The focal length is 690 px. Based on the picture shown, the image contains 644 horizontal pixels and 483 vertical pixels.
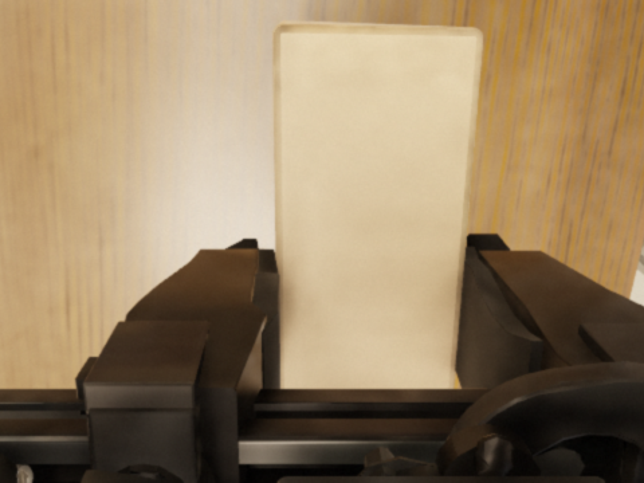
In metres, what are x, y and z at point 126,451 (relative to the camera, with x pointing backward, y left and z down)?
(-0.069, 0.020, 0.021)

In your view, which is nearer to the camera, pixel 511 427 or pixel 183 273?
pixel 511 427

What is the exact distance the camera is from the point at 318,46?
0.10 m

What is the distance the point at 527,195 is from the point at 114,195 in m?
0.13

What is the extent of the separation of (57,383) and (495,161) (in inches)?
6.34

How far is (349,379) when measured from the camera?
0.384 ft

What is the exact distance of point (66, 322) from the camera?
0.22 m

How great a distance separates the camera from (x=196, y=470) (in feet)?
0.23

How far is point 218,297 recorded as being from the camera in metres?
0.09

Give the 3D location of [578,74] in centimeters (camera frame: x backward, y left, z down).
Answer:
(-20.6, -7.5, -4.9)

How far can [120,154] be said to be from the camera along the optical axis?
206mm

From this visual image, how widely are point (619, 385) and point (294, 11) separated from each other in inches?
6.23

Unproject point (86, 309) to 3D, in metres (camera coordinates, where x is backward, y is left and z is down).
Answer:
(-0.222, 0.077, 0.022)

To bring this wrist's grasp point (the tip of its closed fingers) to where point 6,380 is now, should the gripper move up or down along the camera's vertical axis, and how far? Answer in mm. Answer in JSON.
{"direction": "down", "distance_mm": 38}

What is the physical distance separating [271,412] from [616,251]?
0.18m

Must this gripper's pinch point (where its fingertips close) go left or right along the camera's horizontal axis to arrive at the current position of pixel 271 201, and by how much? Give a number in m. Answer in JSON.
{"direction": "left", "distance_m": 0.023}

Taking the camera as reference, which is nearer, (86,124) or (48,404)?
(48,404)

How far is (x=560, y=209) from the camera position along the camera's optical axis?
21.9cm

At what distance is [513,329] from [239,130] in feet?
0.44

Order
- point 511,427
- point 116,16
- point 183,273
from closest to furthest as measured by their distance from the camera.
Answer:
point 511,427
point 183,273
point 116,16

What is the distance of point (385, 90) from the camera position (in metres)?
0.10

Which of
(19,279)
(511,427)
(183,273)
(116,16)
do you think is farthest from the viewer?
(19,279)

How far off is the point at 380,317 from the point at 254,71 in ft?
0.36

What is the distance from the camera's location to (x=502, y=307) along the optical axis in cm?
9.6

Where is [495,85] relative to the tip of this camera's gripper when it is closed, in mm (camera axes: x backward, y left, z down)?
(-84, -44, -55)

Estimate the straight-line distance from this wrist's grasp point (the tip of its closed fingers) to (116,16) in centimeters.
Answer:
12.1

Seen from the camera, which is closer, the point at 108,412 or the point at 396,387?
the point at 108,412
